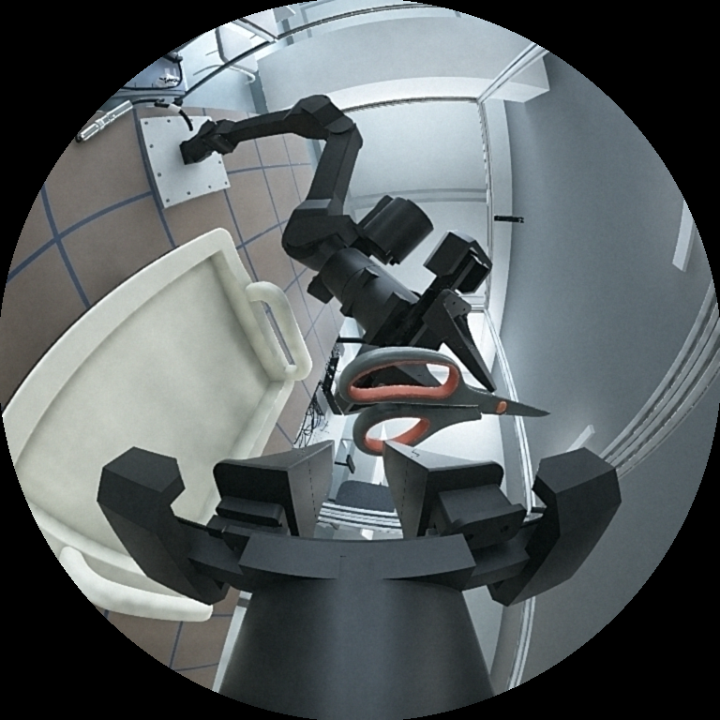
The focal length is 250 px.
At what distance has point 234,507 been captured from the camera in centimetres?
6.6

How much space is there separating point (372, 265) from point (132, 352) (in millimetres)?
235

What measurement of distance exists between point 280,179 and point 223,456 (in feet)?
3.265

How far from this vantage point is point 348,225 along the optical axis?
9.01 inches

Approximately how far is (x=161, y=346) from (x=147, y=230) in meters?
0.395

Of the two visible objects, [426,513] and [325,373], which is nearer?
[426,513]

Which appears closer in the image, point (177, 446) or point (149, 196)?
point (177, 446)

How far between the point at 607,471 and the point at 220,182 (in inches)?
32.47

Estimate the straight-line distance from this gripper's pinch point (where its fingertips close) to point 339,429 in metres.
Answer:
1.612

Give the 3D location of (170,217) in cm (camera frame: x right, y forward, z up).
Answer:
(-42.6, 38.0, 32.1)

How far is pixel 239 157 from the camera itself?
1.776 feet

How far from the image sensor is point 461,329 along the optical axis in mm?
189

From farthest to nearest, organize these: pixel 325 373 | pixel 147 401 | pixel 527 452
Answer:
pixel 325 373
pixel 527 452
pixel 147 401

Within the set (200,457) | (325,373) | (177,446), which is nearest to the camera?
(177,446)

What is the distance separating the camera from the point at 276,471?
69 mm

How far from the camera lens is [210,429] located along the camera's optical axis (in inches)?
9.28

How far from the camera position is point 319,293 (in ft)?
0.912

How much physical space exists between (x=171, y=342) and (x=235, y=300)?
0.323ft

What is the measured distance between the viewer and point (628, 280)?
2.780 feet

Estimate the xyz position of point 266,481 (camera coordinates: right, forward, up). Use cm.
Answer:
(-3.0, 7.0, -3.9)

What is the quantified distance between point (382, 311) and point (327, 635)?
0.646 feet

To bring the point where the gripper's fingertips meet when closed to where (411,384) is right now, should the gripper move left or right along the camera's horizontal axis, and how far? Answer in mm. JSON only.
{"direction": "right", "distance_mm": 40}

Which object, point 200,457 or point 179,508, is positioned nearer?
point 179,508

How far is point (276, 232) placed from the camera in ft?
2.623

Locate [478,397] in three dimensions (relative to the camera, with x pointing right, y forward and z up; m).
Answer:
(0.080, 0.154, -0.025)

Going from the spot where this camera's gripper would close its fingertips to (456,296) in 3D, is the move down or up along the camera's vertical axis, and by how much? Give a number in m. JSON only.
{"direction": "up", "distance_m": 0.097}

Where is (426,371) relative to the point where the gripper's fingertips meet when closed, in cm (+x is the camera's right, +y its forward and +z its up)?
(5.8, 7.0, 4.1)
